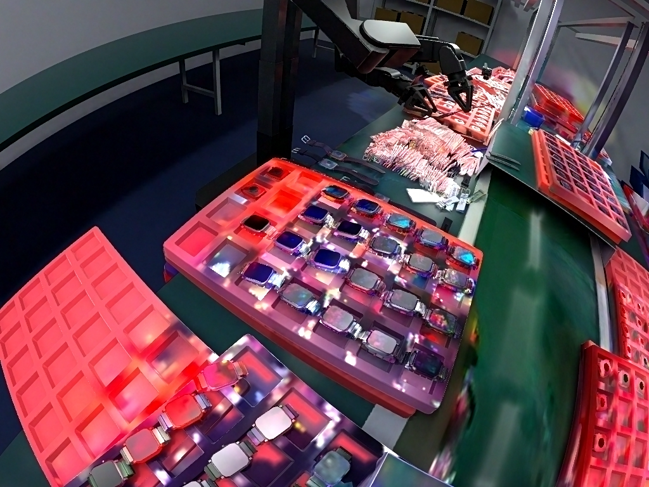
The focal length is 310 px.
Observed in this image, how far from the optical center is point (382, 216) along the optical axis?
589 mm

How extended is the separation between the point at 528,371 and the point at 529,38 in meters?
1.209

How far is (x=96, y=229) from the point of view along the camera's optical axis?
542 millimetres

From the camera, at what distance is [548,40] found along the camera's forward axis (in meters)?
0.951

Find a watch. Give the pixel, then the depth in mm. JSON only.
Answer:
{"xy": [234, 461], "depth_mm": 284}

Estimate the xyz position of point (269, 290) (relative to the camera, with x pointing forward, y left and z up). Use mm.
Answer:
(475, 87, -73)

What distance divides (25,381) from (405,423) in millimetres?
628

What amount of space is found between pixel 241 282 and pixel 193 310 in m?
0.101

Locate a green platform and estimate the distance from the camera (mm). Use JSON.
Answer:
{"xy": [512, 135], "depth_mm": 998}

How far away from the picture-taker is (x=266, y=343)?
1.518ft

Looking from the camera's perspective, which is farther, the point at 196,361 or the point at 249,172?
the point at 249,172

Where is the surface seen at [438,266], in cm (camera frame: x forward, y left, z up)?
(53.4, -20.9, -4.1)

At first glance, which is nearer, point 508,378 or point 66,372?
point 66,372

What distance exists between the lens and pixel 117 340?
387mm

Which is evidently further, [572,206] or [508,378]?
[572,206]

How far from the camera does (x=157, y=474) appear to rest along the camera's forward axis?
0.833 ft

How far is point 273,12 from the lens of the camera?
803mm

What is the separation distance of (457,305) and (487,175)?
1.937ft

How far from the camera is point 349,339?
428mm
